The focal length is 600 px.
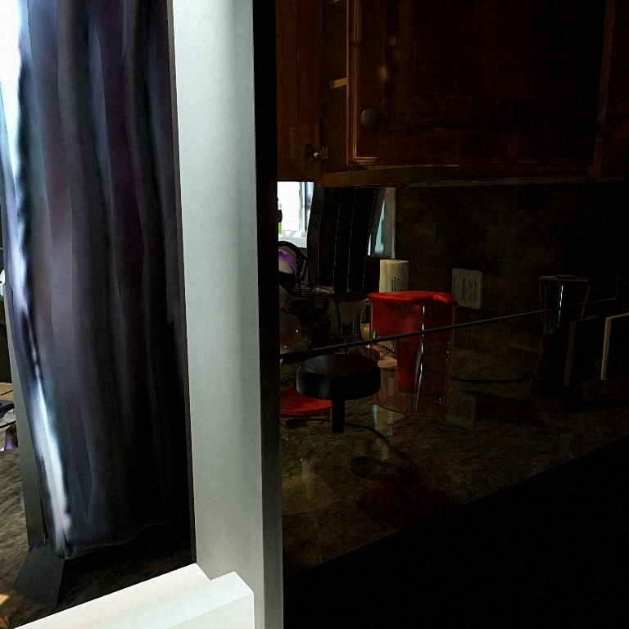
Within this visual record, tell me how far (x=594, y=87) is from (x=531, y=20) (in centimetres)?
15.7

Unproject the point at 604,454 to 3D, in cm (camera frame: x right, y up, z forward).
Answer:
(54.4, -26.2, 111.8)

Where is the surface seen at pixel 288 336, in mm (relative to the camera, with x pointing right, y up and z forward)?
(-60, -51, 1387)

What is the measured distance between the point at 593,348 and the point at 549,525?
0.323 metres

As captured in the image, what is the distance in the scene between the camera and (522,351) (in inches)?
66.46

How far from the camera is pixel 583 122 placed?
1.023m

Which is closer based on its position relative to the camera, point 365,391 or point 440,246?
point 365,391

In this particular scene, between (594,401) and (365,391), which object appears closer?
(365,391)

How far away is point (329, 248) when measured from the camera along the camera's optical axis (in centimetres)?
231.5

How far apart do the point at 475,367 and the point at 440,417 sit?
42.9cm

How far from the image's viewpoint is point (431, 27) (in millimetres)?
953

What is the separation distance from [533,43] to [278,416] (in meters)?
0.821

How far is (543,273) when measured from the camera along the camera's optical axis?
5.264ft

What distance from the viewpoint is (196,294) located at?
1.883 ft

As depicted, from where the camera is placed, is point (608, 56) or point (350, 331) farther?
point (350, 331)

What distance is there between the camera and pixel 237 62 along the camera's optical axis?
1.507ft

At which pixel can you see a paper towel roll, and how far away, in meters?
(395, 269), 1.712 meters

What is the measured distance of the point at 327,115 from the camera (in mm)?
1757
